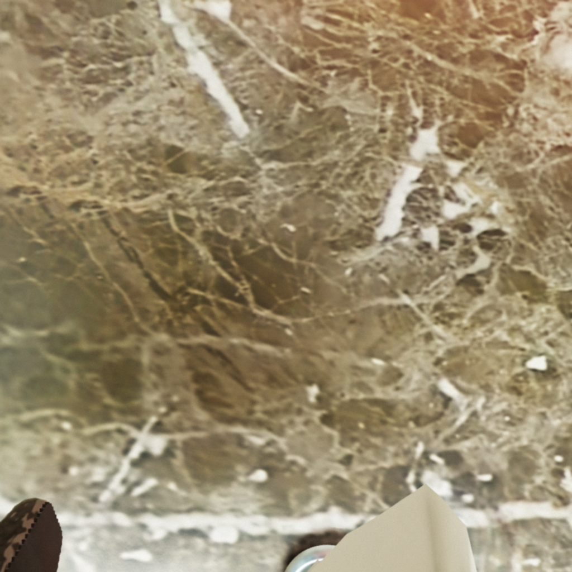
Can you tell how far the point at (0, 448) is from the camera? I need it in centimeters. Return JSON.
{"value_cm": 19.5}
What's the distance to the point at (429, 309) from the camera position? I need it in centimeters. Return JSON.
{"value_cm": 19.7}
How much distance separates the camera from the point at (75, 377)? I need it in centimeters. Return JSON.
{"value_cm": 19.6}
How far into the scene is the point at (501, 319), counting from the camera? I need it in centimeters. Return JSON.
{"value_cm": 19.7}
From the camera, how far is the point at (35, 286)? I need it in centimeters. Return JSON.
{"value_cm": 19.7}
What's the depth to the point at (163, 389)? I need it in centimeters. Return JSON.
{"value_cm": 19.6}
